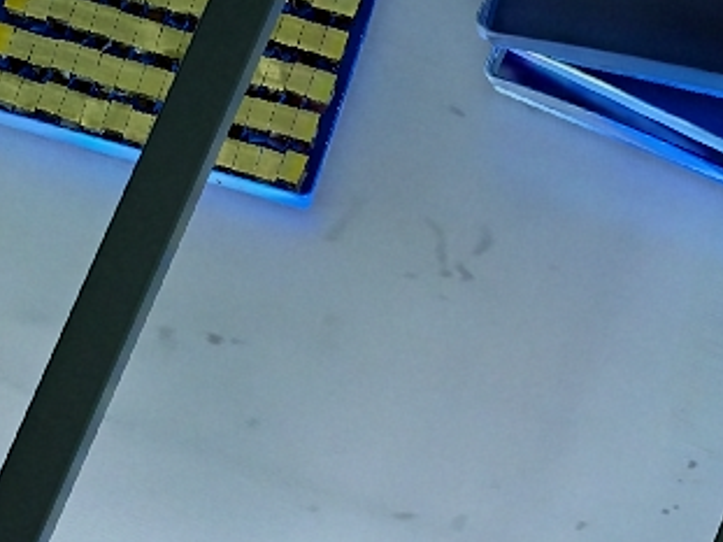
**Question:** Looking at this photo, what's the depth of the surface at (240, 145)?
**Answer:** 4.54 metres

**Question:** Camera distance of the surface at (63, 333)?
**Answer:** 3.44 metres

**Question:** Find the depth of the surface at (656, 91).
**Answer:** 4.47 metres

